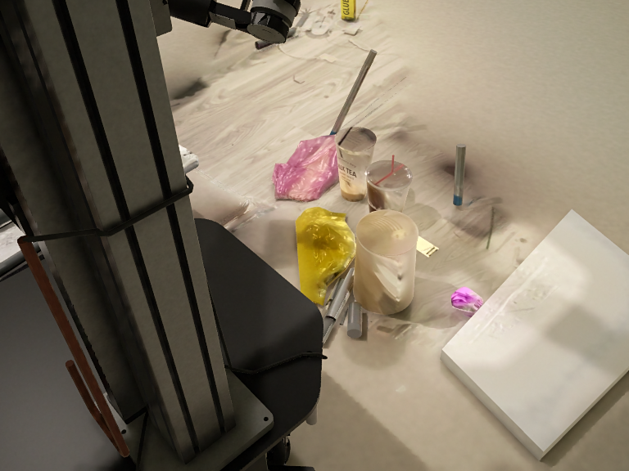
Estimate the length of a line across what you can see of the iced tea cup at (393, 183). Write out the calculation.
Actual span ≈ 10.4 cm
Endpoints: (366, 183), (410, 183)
Span in pixels = 410 − 366 = 44 px
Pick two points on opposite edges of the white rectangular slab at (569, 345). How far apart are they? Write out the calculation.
Actual span ≈ 29.9 cm
Endpoints: (502, 283), (613, 385)
Span in pixels = √((613 − 502)² + (385 − 283)²) = 151 px
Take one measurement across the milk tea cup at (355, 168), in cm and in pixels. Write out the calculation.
Actual span ≈ 19.7 cm
Endpoints: (355, 126), (355, 201)
Span in pixels = 201 − 126 = 75 px
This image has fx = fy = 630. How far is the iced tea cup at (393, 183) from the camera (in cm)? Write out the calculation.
Depth = focal length × actual span ÷ span in pixels = 630 × 10.4 ÷ 44 = 148.9 cm
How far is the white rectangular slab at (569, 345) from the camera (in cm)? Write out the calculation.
Depth = focal length × actual span ÷ span in pixels = 630 × 29.9 ÷ 151 = 124.7 cm
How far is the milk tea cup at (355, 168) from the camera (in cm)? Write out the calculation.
Depth = focal length × actual span ÷ span in pixels = 630 × 19.7 ÷ 75 = 165.5 cm
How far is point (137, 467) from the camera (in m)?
0.773
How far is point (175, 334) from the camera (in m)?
0.633
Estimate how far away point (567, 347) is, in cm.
126.7
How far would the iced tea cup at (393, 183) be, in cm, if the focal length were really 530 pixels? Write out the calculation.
Depth = focal length × actual span ÷ span in pixels = 530 × 10.4 ÷ 44 = 125.3 cm
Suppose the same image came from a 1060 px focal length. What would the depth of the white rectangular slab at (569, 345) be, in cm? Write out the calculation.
Depth = focal length × actual span ÷ span in pixels = 1060 × 29.9 ÷ 151 = 209.9 cm
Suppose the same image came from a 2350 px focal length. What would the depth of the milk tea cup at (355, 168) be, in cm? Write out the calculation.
Depth = focal length × actual span ÷ span in pixels = 2350 × 19.7 ÷ 75 = 617.3 cm
